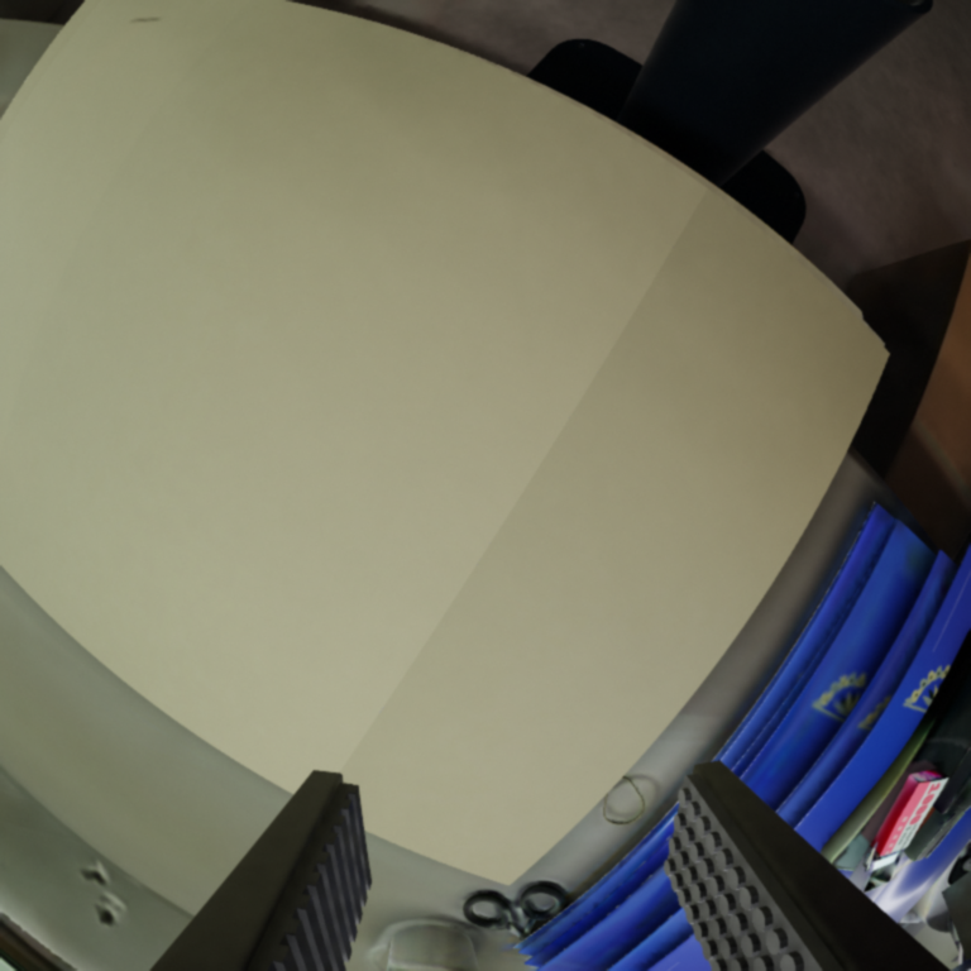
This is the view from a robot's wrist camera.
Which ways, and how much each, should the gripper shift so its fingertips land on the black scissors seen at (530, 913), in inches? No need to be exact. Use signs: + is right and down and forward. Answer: [+1, +10, +8]
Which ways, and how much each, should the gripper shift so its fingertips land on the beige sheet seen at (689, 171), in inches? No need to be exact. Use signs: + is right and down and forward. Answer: [+4, -8, +5]
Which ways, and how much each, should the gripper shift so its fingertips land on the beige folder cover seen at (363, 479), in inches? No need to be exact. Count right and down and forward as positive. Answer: [-2, -2, +6]
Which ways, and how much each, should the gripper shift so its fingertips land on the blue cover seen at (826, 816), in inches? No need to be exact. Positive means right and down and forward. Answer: [+7, +5, +5]
